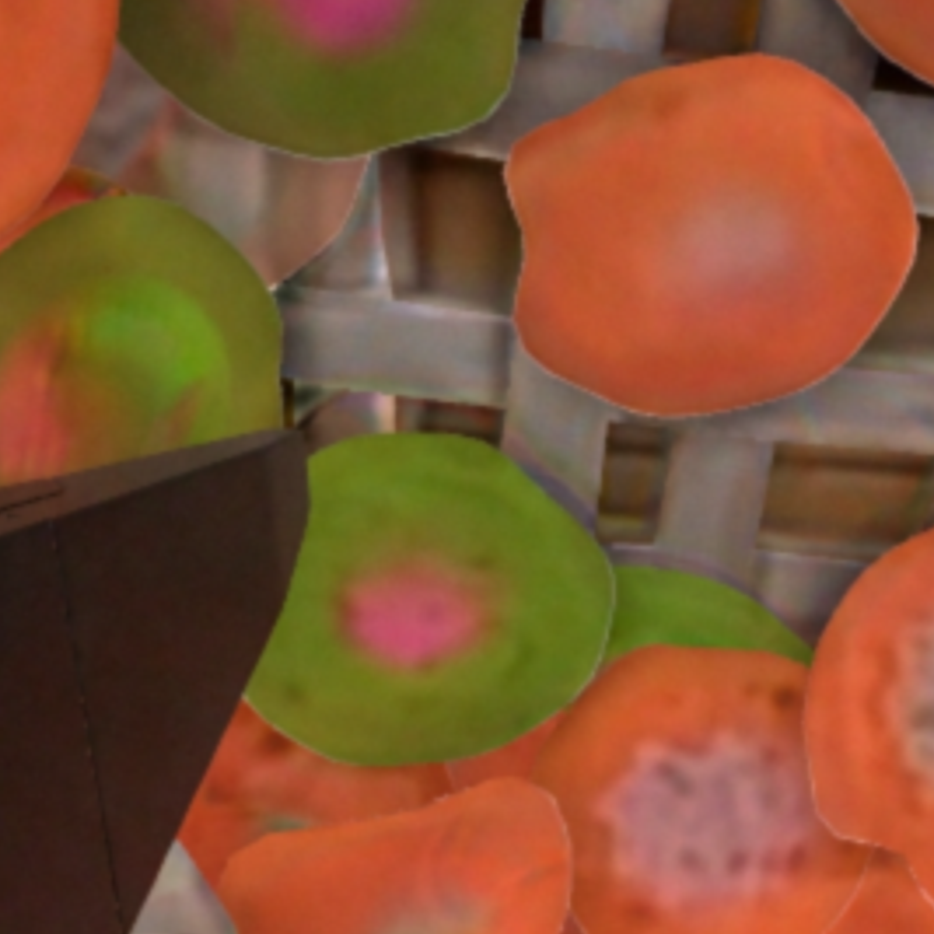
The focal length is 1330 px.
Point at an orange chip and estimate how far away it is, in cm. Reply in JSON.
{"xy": [753, 169], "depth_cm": 19.5}
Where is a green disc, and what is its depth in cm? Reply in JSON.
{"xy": [407, 557], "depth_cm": 21.7}
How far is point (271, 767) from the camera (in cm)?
22.8
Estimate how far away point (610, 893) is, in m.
0.241
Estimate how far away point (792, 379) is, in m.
0.212
